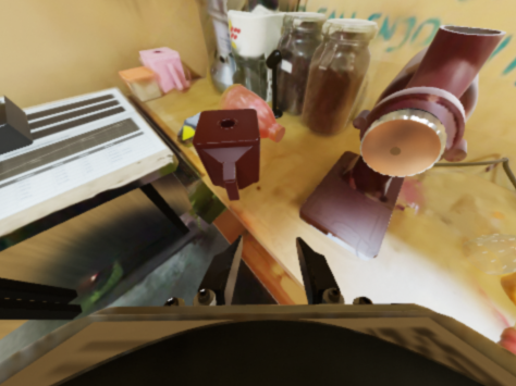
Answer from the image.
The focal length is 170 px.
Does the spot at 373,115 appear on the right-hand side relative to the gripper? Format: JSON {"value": true}
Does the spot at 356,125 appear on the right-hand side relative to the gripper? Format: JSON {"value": true}
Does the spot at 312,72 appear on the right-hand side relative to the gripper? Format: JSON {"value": true}
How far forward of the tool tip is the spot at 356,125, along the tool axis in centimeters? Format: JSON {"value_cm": 5.5}
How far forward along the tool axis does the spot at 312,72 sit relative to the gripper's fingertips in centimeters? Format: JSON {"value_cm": 28.9}
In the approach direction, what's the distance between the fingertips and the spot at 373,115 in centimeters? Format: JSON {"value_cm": 4.0}
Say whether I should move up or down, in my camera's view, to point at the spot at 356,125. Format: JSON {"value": "up"}
